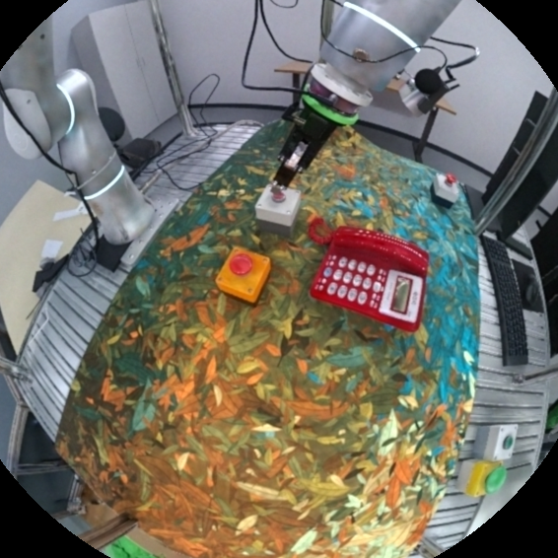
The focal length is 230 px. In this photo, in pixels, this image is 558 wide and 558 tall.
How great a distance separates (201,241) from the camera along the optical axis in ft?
1.64

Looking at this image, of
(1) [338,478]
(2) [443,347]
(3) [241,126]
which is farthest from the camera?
(3) [241,126]

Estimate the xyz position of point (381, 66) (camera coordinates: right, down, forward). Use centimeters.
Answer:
(11.0, -21.9, 15.0)

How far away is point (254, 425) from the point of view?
0.33m

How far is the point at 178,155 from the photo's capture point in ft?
2.25

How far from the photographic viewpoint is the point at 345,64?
161 mm

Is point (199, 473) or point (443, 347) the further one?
point (443, 347)

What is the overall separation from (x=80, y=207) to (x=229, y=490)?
1008 mm

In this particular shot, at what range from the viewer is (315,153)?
0.30 meters

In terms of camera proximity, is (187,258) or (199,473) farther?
(187,258)

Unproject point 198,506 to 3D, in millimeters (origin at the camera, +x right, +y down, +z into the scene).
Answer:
(-133, 398, 243)

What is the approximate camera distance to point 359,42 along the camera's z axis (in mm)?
132

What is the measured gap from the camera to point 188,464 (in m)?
0.29

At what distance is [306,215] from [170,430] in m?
0.54

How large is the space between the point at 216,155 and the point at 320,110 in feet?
1.81

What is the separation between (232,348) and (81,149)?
48.1 cm

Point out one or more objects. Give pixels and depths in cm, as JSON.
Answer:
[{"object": "black keyboard", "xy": [515, 351], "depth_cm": 32.4}, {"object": "orange box", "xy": [239, 277], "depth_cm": 38.2}, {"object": "white box", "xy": [274, 216], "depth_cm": 44.7}, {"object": "red telephone handset", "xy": [405, 248], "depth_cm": 37.5}]

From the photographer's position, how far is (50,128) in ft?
0.56
